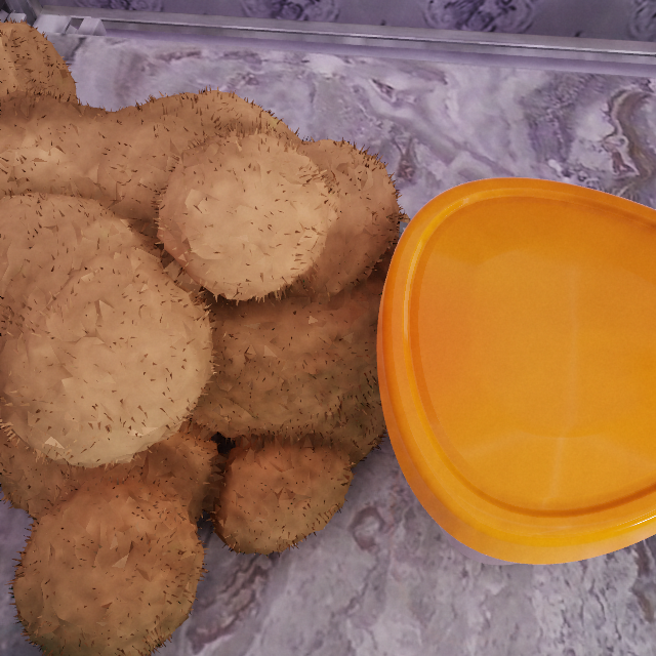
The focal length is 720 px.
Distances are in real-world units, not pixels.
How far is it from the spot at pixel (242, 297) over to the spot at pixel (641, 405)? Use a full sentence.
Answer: The real-world distance between the spot at pixel (242, 297) and the spot at pixel (641, 405) is approximately 9.5 cm.
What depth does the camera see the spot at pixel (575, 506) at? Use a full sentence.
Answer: The spot at pixel (575, 506) is at a depth of 14.6 cm.
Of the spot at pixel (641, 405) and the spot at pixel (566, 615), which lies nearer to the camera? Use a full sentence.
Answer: Comparing how far the spot at pixel (641, 405) and the spot at pixel (566, 615) are from the camera, the nearer is the spot at pixel (641, 405).
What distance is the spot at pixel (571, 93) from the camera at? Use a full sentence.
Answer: The spot at pixel (571, 93) lies at roughly 33.7 cm from the camera.
